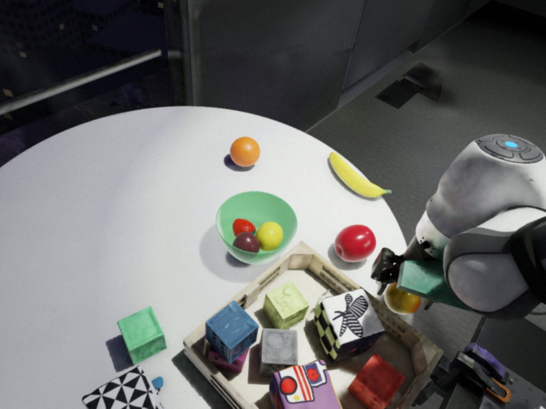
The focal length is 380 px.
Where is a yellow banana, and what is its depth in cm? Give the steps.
Location: (361, 188)
Endpoints: (330, 161), (379, 195)
Size in the image = √((379 − 330)² + (195 − 161)²) = 60 px
Actual size ≈ 15.1 cm
Distance from the camera = focal length × actual size / size in the image = 380 × 15.1 / 60 = 95.6 cm
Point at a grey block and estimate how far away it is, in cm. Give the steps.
Location: (270, 358)
Endpoints: (259, 351), (297, 353)
Size in the image = √((297 − 259)² + (353 − 351)²) = 38 px
Actual size ≈ 6.1 cm
Distance from the camera = focal length × actual size / size in the image = 380 × 6.1 / 38 = 61.0 cm
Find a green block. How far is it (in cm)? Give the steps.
Location: (139, 342)
Endpoints: (132, 313), (152, 355)
Size in the image = √((152 − 132)² + (355 − 313)²) = 47 px
Actual size ≈ 7.4 cm
Distance from the camera = focal length × actual size / size in the image = 380 × 7.4 / 47 = 59.8 cm
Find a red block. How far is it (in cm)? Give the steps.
Location: (371, 389)
Endpoints: (362, 402), (391, 365)
Size in the image = √((391 − 362)² + (402 − 365)²) = 47 px
Actual size ≈ 7.3 cm
Distance from the camera = focal length × actual size / size in the image = 380 × 7.3 / 47 = 59.0 cm
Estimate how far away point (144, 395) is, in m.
0.492
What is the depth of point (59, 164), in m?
0.867
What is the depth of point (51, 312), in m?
0.634
